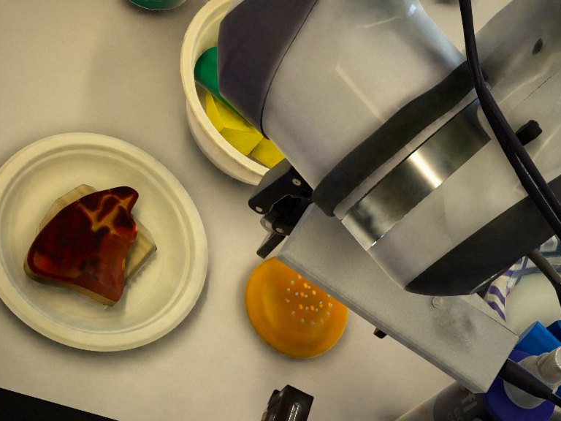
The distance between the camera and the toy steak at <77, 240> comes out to 101.5 cm.
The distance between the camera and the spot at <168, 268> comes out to 105.1 cm.
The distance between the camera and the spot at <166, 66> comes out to 112.3 cm.
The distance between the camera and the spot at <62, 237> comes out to 101.2 cm.
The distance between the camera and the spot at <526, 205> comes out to 72.7 cm.
